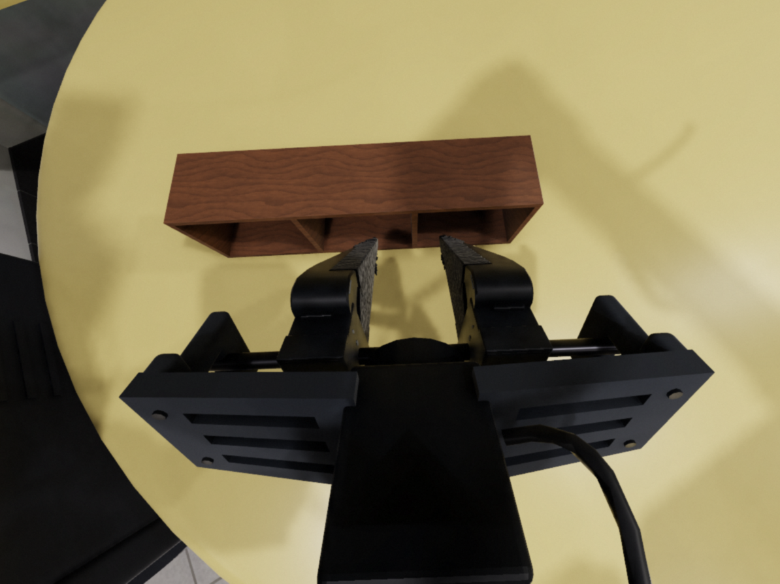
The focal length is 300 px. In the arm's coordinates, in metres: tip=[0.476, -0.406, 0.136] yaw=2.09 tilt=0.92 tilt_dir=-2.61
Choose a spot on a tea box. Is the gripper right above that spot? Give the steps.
Tea box: at (281, 213)
Spot straight below the gripper: (410, 269)
Error right in the picture ≈ -0.080 m
Error up in the picture ≈ 0.020 m
Picture right, in the arm's axes = (cos(yaw), sin(yaw)) = (cos(2.09), sin(2.09)) = (-0.496, 0.868)
Picture up, in the arm's axes = (-sin(yaw), cos(yaw)) = (-0.868, -0.496)
Move = error right × picture right + error up × picture up = -0.080 × (-0.496, 0.868) + 0.020 × (-0.868, -0.496) = (0.022, -0.079) m
Target = tip + move = (0.476, -0.406) + (0.022, -0.079) = (0.498, -0.485) m
Length of the move = √(0.022² + (-0.079)²) = 0.082 m
Lined up (within 0.02 m)? 0.082 ≥ 0.02, so no
